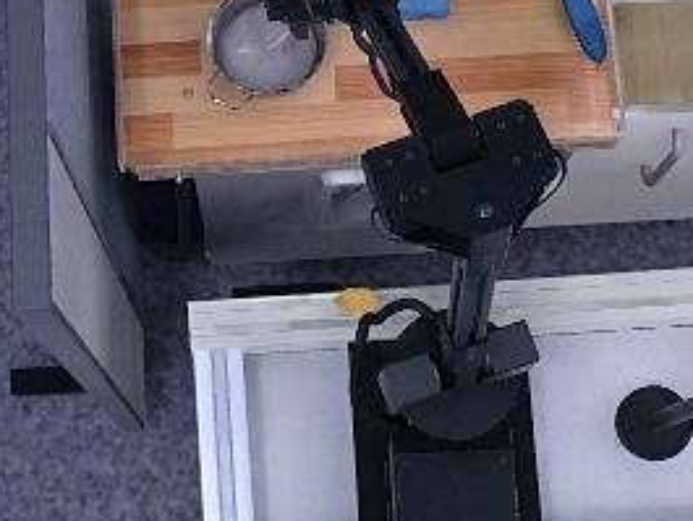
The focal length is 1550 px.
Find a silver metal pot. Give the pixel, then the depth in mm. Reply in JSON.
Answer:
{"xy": [270, 61], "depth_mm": 1288}

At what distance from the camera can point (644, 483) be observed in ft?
4.18

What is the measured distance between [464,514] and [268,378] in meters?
0.21

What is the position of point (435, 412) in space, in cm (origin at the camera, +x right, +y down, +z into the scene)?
(6.4, 11.0, 114.7)

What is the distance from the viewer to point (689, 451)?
1.28 meters

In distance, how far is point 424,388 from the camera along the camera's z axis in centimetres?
110.3

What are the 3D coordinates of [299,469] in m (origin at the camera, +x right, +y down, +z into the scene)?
(-0.038, 0.169, 1.263)

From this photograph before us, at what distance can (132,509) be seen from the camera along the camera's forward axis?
173.0 centimetres

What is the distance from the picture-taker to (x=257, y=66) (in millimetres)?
1287

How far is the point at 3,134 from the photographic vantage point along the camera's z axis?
1812 millimetres

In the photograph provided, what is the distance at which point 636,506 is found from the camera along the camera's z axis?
1.27 meters

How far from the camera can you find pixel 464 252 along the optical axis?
897mm

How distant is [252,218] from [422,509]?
473 millimetres
